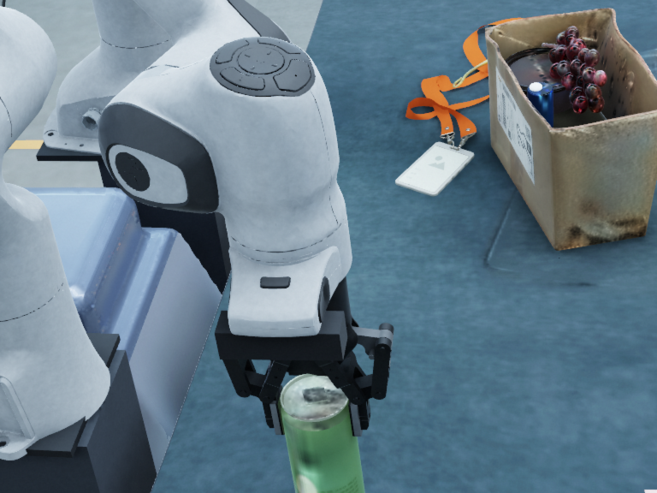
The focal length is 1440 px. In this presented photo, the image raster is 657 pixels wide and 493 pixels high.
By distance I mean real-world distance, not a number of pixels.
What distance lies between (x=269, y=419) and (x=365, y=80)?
2.609ft

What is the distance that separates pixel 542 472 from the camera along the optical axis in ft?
4.26

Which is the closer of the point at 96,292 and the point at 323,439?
the point at 323,439

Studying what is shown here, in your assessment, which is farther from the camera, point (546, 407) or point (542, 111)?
point (542, 111)

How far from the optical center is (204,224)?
184.5cm

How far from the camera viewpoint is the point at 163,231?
173.4 cm

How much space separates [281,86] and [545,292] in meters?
0.62

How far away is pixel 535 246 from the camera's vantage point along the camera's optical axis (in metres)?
1.56

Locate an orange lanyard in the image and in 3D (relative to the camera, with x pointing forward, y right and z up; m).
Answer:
(432, 92), at (1.827, 0.132, 0.195)

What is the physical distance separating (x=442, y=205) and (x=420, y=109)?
8.19 inches

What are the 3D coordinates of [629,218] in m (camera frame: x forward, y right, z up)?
(1.537, 0.321, 0.030)

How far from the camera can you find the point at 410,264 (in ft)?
5.11

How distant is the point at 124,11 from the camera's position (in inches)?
66.29

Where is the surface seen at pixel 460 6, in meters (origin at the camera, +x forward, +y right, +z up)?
(2.006, 0.184, 0.334)

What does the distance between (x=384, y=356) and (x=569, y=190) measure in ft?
1.55

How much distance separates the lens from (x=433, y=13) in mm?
1999

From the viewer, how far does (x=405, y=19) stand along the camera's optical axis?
6.540 feet

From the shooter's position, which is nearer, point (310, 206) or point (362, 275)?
point (310, 206)
